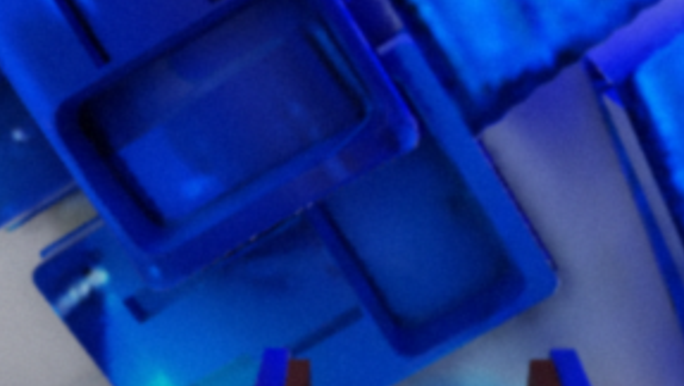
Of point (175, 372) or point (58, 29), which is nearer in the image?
point (58, 29)

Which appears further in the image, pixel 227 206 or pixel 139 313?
pixel 139 313

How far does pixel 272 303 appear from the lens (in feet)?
0.817

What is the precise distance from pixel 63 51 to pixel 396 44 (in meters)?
0.094

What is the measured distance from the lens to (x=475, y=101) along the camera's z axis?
15.4 cm

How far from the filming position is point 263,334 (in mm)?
252

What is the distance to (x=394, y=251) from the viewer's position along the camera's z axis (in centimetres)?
26.5

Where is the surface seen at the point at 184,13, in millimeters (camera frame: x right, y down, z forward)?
(-41, -47, 198)

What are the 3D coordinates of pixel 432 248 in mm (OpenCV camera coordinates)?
(31, 19, 265)

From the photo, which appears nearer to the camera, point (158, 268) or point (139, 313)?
point (158, 268)

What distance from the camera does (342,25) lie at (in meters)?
0.196

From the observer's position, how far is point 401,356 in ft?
0.827

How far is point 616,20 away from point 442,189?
0.117 meters

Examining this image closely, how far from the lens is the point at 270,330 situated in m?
0.251

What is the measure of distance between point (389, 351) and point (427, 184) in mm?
56

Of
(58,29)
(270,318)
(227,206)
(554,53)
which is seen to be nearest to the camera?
(554,53)

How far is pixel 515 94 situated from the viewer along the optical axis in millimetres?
153

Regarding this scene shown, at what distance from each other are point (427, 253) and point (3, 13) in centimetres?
15.0

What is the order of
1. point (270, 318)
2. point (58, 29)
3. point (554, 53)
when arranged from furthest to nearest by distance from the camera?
point (270, 318) → point (58, 29) → point (554, 53)

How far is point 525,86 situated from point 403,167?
0.107 metres

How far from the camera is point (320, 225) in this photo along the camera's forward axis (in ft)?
0.822

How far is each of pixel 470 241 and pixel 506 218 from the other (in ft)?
0.088

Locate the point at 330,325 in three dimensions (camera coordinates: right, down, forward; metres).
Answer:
(-0.004, 0.044, 0.258)
